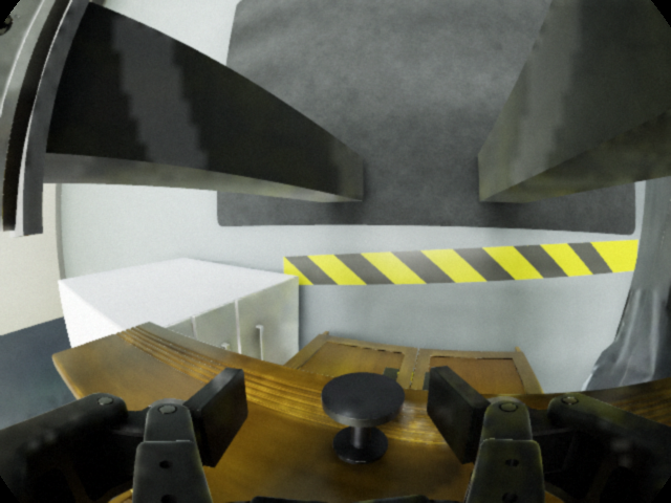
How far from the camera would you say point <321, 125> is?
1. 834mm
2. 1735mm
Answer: 1
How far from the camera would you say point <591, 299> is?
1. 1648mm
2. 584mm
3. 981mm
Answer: 2
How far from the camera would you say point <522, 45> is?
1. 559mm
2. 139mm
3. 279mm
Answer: 1
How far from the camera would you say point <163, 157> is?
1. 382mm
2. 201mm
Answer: 2
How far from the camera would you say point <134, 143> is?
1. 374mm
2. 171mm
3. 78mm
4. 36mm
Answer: 2
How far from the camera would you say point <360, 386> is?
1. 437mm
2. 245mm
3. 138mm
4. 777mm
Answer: 3
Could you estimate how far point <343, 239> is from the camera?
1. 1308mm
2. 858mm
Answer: 2
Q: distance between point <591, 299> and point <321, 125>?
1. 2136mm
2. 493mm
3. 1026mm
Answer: 3
